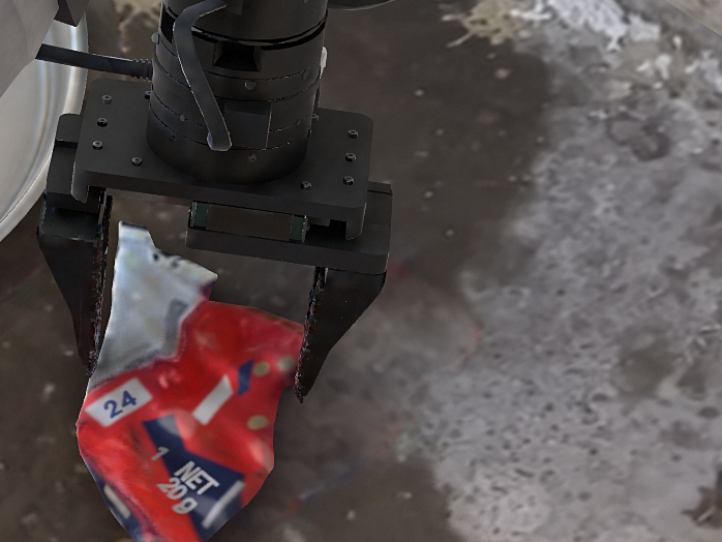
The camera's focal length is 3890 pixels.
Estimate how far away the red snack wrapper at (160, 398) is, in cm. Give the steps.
True size: about 6.9 cm
Edges: (88, 383), (274, 423)
Size in pixels = sqrt((274 - 88)^2 + (423 - 383)^2) = 190 px
Distance from the camera = focal length * true size / size in pixels = 3890 * 6.9 / 190 = 141.3 cm
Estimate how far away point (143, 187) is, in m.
1.343
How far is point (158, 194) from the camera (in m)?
1.344
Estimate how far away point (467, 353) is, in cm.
146.0
